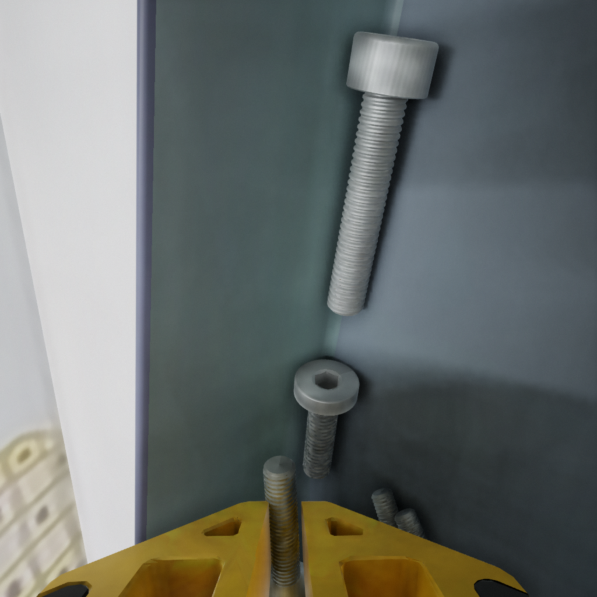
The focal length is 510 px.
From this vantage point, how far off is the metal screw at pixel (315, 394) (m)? About 0.095 m.
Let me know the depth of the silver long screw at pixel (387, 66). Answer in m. It's about 0.070 m away.
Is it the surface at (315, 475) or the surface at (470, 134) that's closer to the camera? The surface at (470, 134) is closer to the camera.
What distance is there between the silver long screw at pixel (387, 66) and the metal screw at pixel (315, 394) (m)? They're about 0.057 m apart.
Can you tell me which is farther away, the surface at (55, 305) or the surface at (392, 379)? The surface at (55, 305), it's more distant.
